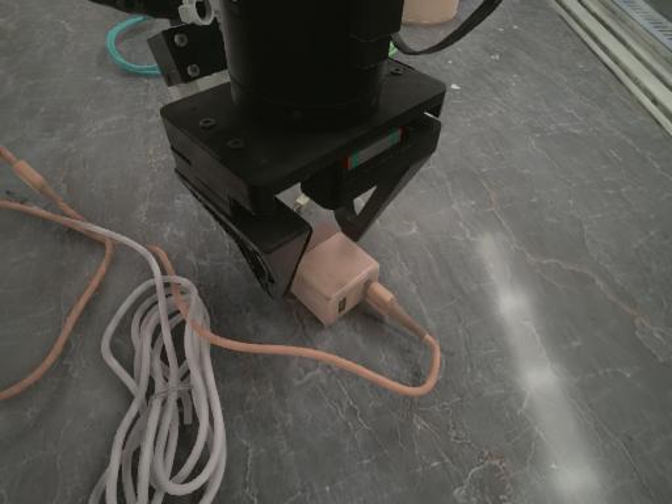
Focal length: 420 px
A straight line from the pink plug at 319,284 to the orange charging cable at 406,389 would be 0.068 metres long.
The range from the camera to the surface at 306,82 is 0.136 metres.
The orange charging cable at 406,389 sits 0.183 metres from the camera.
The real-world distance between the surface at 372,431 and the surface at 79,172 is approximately 0.272 metres.
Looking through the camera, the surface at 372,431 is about 0.197 metres away.
